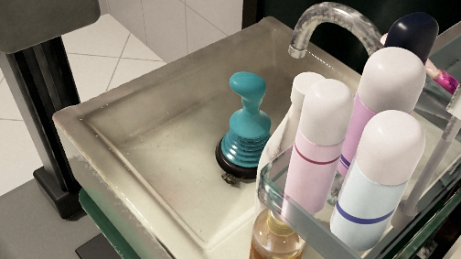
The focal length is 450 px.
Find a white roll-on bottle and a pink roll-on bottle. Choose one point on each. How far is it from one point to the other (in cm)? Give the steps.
White roll-on bottle: at (357, 222), depth ≈ 22.9 cm
Pink roll-on bottle: at (319, 171), depth ≈ 23.1 cm
Offset in the image plane ≈ 3.2 cm
Depth offset = 23.1 - 22.9 = 0.2 cm
Total distance = √(offset in the image plane² + depth offset²) = √(3.2² + 0.2²) = 3.2 cm
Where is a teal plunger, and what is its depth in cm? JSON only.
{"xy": [240, 155], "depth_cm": 63.7}
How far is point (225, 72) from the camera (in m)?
0.727
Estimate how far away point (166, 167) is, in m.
0.622
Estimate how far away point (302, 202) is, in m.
0.252
